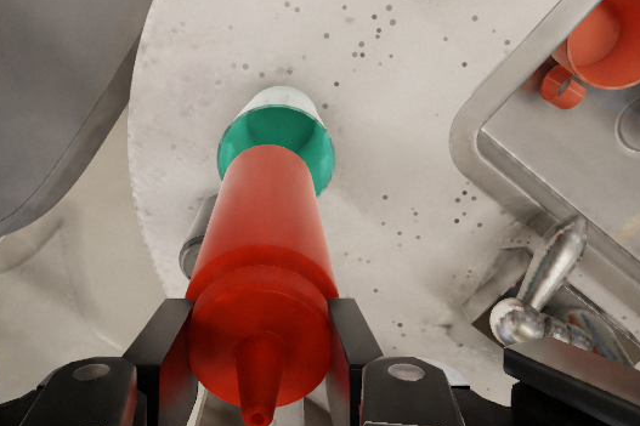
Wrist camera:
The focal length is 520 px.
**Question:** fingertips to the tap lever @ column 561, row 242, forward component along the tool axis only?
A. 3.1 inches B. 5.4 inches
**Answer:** B

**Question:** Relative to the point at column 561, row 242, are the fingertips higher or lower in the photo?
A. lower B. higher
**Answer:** A

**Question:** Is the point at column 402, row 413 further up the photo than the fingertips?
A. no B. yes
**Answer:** A

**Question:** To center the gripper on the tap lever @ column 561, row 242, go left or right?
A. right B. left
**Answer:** A

